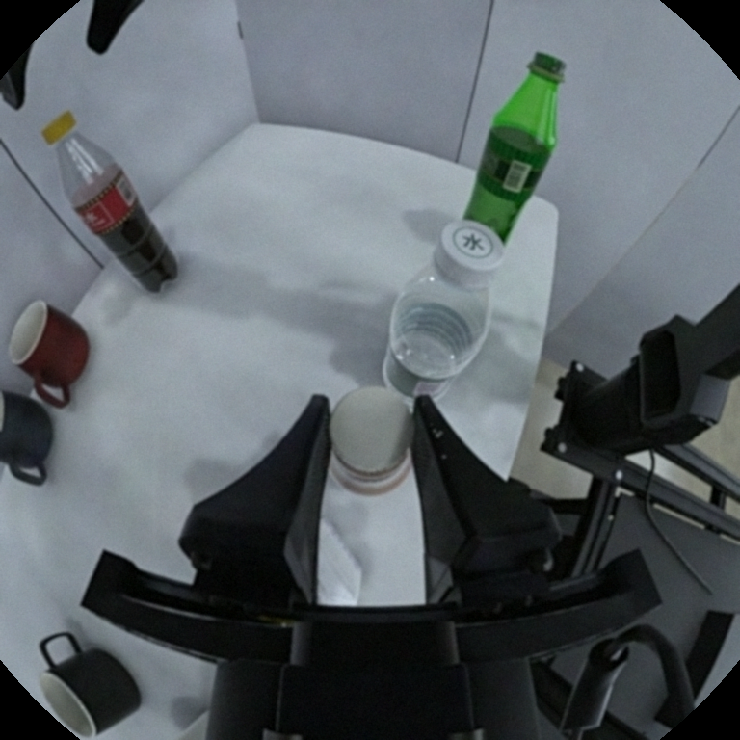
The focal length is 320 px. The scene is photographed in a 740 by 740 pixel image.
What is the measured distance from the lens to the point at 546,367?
1.118 m

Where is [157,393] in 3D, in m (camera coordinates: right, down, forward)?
(-0.220, 0.024, 0.285)

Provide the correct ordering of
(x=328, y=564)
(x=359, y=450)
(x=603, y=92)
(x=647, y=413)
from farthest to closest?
1. (x=603, y=92)
2. (x=647, y=413)
3. (x=328, y=564)
4. (x=359, y=450)

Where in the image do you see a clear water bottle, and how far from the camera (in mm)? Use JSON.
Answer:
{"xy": [451, 316], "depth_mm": 156}

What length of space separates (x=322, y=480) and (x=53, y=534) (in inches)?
16.17

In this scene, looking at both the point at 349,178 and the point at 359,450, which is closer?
the point at 359,450

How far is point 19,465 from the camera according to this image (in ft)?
0.665

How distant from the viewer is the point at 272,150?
16.96 inches

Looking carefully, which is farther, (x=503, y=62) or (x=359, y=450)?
(x=503, y=62)

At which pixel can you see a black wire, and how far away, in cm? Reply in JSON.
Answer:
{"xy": [650, 479], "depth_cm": 28.4}

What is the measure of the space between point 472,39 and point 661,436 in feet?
1.591

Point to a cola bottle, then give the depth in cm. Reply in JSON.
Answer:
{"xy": [119, 224], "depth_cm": 21.9}

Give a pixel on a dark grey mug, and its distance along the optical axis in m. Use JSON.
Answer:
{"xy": [29, 454], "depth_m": 0.211}

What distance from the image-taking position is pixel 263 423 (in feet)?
0.915

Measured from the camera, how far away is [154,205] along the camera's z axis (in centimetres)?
38.4

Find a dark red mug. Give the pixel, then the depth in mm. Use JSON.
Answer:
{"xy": [63, 348], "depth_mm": 243}

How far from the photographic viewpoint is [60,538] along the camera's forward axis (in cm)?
21.7

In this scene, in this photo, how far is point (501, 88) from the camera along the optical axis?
29.2 cm

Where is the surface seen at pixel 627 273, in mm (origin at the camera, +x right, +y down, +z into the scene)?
(536, -201, 503)

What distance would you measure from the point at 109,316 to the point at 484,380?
1.481ft

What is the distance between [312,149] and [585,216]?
1.571ft

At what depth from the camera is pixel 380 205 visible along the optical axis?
37.8 centimetres

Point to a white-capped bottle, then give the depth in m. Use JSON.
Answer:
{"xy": [383, 420], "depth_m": 0.115}
